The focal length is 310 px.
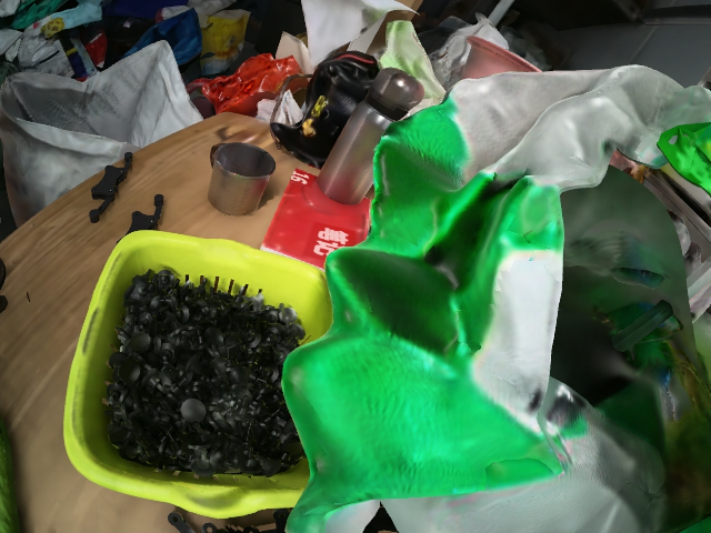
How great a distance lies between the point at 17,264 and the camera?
162 millimetres

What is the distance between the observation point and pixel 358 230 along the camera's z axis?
0.402m

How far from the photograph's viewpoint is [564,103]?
0.094 meters

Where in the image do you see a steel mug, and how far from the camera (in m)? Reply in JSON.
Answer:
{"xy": [232, 162], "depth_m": 0.330}

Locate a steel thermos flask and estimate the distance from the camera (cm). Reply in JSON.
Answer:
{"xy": [360, 133], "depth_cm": 35.2}

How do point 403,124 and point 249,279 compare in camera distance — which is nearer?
point 403,124

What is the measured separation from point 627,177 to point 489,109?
0.086 m

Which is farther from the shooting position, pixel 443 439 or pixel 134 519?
pixel 134 519

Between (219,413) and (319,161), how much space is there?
380 mm

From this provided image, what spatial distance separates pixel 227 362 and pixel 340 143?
0.292 metres

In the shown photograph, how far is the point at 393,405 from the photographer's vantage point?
0.080m

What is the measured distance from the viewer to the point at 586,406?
0.470ft

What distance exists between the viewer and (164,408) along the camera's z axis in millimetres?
158

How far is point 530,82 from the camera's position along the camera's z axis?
117 mm

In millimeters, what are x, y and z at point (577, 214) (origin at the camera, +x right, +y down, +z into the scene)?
(140, -33, 163)

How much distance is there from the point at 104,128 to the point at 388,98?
528 mm

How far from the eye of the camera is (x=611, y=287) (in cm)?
26.8

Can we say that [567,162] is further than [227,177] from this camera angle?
No

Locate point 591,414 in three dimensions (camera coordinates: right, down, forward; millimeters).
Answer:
(150, 94, 145)
